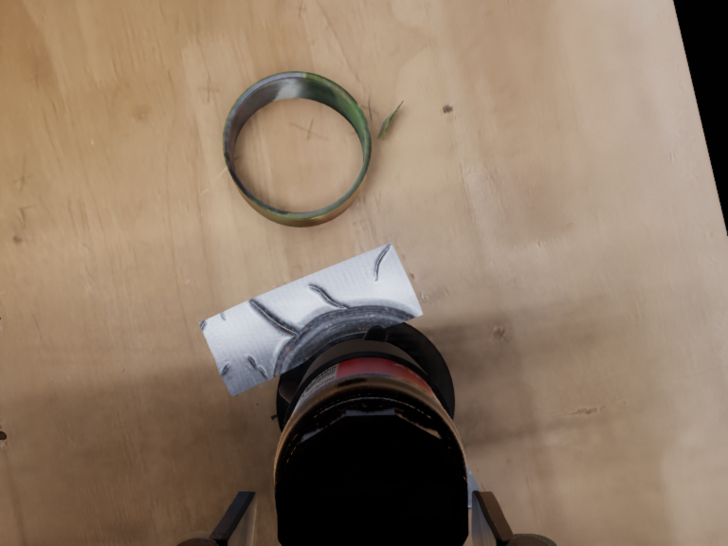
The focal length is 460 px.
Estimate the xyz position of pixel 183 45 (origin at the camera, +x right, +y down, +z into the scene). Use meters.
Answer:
(-0.109, -0.138, 0.277)

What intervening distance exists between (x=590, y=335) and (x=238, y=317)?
0.695ft

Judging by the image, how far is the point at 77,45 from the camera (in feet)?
0.91

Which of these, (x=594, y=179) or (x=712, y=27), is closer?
(x=594, y=179)

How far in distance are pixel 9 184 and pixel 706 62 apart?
2.422 ft

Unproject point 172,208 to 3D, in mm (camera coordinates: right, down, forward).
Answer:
(-115, -39, 275)

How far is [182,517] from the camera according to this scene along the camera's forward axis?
27.3 centimetres

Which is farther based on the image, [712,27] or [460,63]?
[712,27]

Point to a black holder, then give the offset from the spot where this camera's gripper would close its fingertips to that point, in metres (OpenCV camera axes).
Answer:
(408, 342), offset (0.025, -0.055, 0.075)

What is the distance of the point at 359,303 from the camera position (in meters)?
0.28

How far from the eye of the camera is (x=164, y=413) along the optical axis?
0.897ft

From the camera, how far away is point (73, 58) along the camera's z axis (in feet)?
0.91

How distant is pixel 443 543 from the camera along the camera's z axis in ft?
0.48

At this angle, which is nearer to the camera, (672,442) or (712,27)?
(672,442)

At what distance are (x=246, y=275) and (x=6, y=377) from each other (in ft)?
0.51

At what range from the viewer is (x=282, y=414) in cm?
27.1

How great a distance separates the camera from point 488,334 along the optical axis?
275mm

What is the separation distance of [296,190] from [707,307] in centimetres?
25.8

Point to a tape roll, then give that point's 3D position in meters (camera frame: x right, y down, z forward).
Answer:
[292,87], at (-0.041, -0.107, 0.265)
